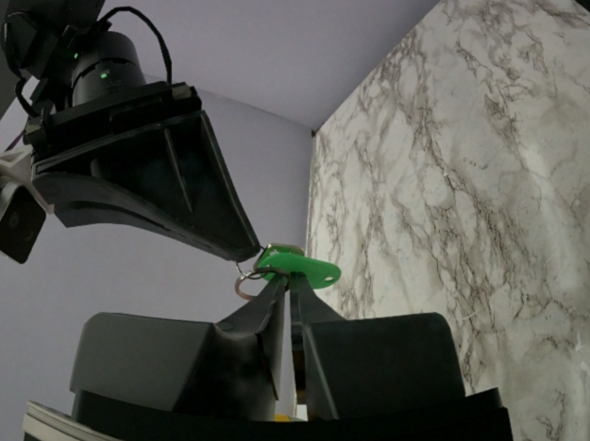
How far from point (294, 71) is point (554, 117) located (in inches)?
25.07

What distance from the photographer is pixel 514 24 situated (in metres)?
0.251

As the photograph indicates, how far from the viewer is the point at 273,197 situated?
0.746 metres

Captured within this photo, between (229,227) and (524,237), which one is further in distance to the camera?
(524,237)

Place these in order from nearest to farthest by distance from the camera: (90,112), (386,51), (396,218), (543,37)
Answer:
(90,112) → (543,37) → (396,218) → (386,51)

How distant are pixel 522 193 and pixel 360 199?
1.062ft

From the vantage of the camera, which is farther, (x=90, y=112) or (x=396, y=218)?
(x=396, y=218)

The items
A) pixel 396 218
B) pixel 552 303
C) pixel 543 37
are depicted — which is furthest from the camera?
pixel 396 218

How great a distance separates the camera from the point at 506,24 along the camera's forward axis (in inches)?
10.43

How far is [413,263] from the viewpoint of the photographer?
0.375m

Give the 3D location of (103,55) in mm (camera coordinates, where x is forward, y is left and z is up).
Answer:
(139, 129, 112)

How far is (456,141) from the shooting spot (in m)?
0.346

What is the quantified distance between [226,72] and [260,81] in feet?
0.330

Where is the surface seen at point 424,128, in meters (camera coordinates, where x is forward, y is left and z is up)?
(0.413, -0.210, 0.149)

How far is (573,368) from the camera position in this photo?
139 millimetres

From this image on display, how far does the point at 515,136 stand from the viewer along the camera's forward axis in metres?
0.256

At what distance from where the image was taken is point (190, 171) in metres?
0.143

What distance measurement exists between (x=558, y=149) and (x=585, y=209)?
0.241ft

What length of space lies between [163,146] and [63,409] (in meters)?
0.620

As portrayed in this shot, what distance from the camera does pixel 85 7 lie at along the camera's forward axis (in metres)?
0.130

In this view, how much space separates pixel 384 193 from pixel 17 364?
32.24 inches

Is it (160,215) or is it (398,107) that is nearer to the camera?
(160,215)

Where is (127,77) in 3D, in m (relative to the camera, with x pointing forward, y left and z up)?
(0.140, 0.104, 0.089)
